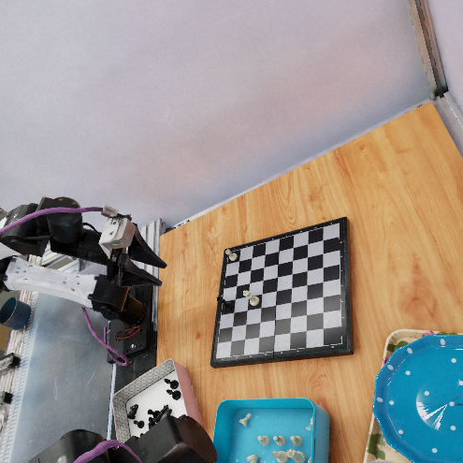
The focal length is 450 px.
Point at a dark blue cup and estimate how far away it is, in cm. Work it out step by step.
Location: (14, 313)
Endpoints: (8, 327), (21, 301)
Size in pixels = √((21 - 8)² + (327 - 301)²) = 29 px
Actual size ≈ 8.8 cm
Depth = focal length × actual size / size in pixels = 450 × 8.8 / 29 = 136.6 cm
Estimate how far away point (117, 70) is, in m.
0.919
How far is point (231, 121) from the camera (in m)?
1.026
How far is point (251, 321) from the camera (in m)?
0.900
